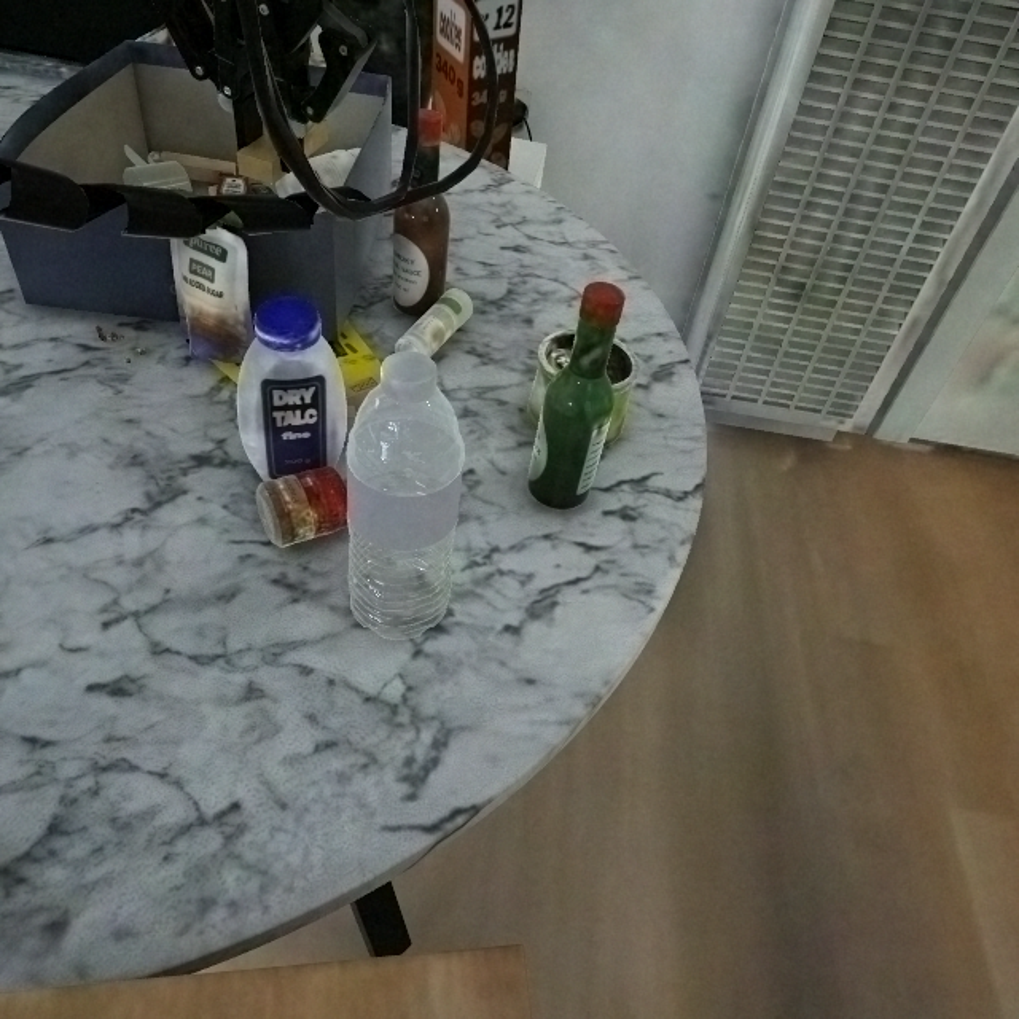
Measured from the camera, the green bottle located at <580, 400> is 0.557 m away.
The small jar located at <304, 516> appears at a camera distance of 0.550 m.
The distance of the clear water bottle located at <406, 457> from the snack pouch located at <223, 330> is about 0.330 m.
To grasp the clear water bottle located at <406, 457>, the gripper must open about 0.061 m.
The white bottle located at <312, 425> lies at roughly 0.574 m from the camera.
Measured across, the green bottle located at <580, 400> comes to 0.048 m.
